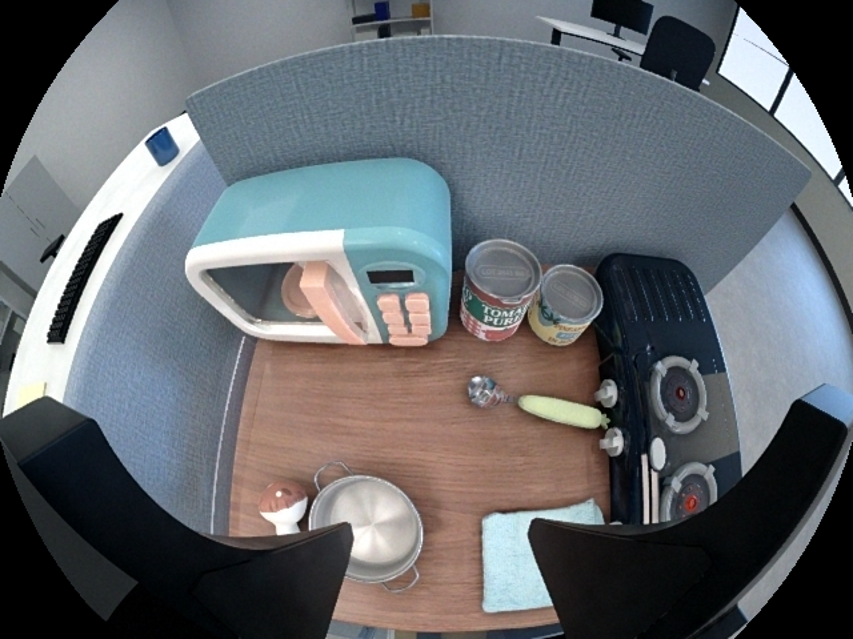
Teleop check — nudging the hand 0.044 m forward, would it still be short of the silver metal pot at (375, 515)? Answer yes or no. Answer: Yes.
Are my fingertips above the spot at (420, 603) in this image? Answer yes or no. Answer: Yes.
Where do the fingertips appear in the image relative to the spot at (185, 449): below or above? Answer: Below.
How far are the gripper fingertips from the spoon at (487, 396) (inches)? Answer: 7.3 in.
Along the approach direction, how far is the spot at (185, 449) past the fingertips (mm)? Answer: 136 mm.
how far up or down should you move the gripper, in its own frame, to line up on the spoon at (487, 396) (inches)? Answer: Down: 1.0 in.
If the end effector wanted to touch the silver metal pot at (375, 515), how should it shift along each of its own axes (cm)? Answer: Left: 5.3 cm, down: 11.7 cm and forward: 10.9 cm.
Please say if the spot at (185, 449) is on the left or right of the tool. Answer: Left.
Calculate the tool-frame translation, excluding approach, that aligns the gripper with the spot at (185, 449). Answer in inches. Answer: Left: 11.3 in and down: 3.8 in.
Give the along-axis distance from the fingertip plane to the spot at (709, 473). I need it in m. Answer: 0.056 m.
